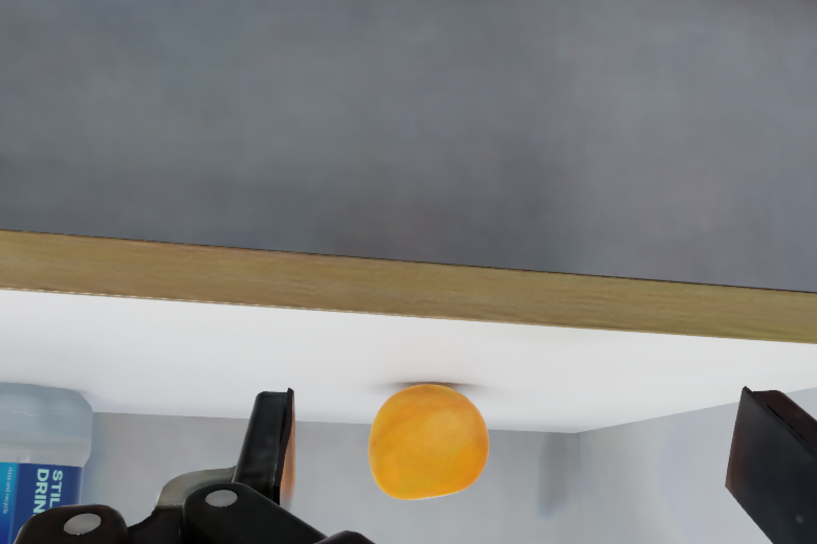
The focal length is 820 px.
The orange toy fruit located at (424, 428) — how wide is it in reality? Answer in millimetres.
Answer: That'd be about 53 millimetres.
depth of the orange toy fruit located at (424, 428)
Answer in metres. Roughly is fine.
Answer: It's about 0.35 metres away.
